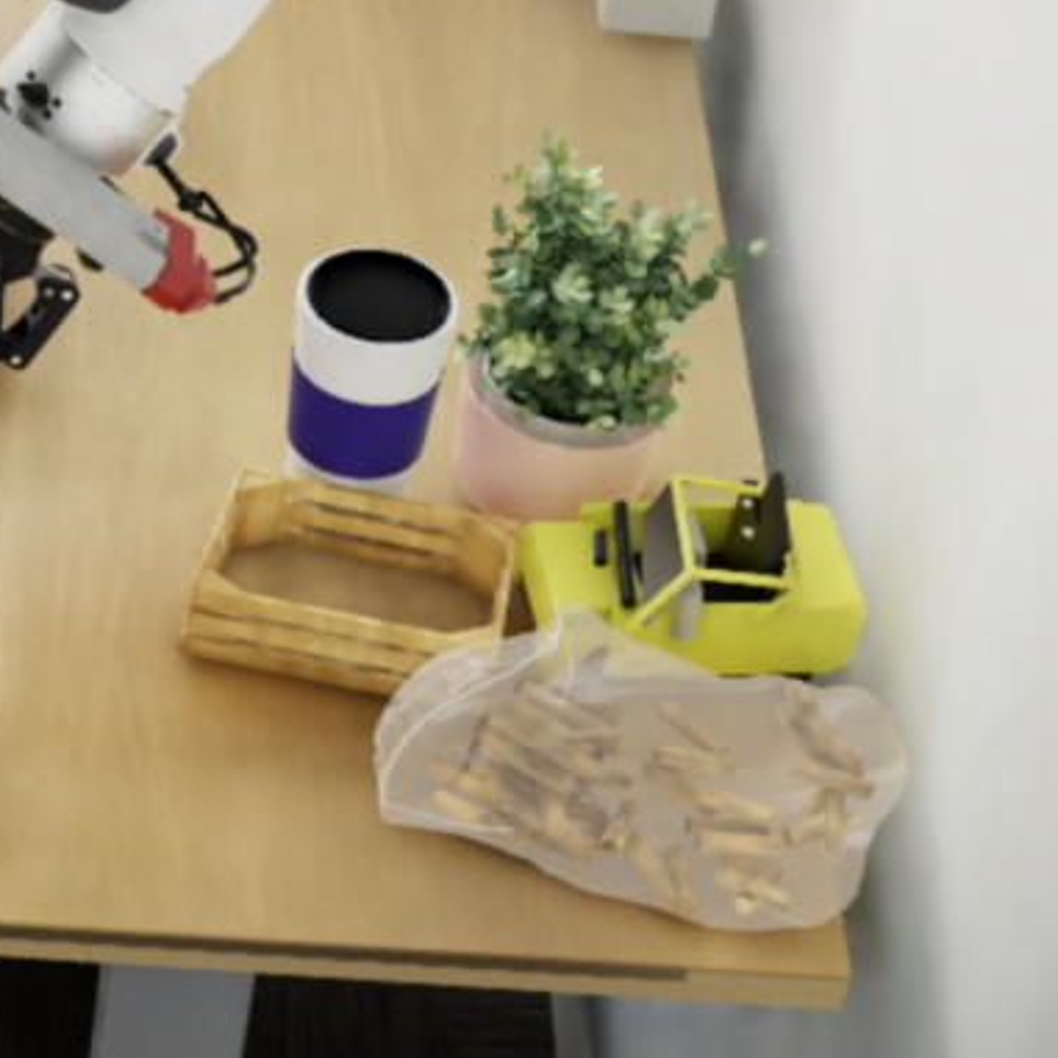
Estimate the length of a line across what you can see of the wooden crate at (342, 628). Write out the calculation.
True size ≈ 17.5 cm
Edges: (200, 557), (504, 618)
Size in the image = √((504 − 200)² + (618 − 557)²) = 310 px
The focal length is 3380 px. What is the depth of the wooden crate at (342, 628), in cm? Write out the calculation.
Depth = focal length × true size ÷ size in the image = 3380 × 17.5 ÷ 310 = 190.8 cm
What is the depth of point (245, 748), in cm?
185.7
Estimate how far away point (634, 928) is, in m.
1.795
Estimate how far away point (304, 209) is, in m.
2.209
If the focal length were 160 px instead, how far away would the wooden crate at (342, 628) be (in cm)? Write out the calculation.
Depth = focal length × true size ÷ size in the image = 160 × 17.5 ÷ 310 = 9.0 cm
